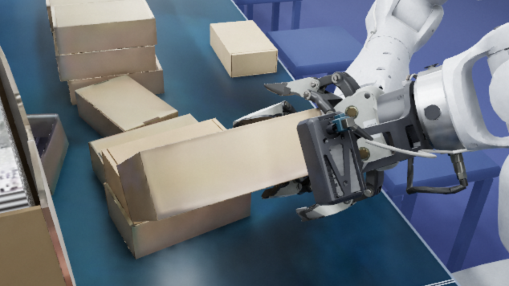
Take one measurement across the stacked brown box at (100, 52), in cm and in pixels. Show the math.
True size ≈ 18.8 cm
Opposite edges: (56, 57), (154, 46)
Size in the image = √((154 − 56)² + (57 − 46)²) = 99 px
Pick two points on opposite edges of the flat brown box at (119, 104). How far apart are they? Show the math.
True size ≈ 15.9 cm
Opposite edges: (79, 116), (155, 94)
Size in the image = √((155 − 79)² + (116 − 94)²) = 79 px
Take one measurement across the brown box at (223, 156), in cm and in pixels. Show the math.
True size ≈ 6.1 cm
Opposite edges: (216, 131), (234, 197)
Size in the image = √((234 − 216)² + (197 − 131)²) = 68 px
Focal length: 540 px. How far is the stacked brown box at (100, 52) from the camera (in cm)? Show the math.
Distance from the camera = focal length × true size / size in the image = 540 × 18.8 / 99 = 102.5 cm
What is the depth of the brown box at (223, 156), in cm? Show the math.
Distance from the camera = focal length × true size / size in the image = 540 × 6.1 / 68 = 48.4 cm
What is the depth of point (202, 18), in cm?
152.0
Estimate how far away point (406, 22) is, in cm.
94.5
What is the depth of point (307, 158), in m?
0.422
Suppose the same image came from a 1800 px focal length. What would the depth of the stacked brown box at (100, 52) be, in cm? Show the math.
Distance from the camera = focal length × true size / size in the image = 1800 × 18.8 / 99 = 341.8 cm
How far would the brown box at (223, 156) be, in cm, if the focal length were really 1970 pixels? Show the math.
Distance from the camera = focal length × true size / size in the image = 1970 × 6.1 / 68 = 176.7 cm
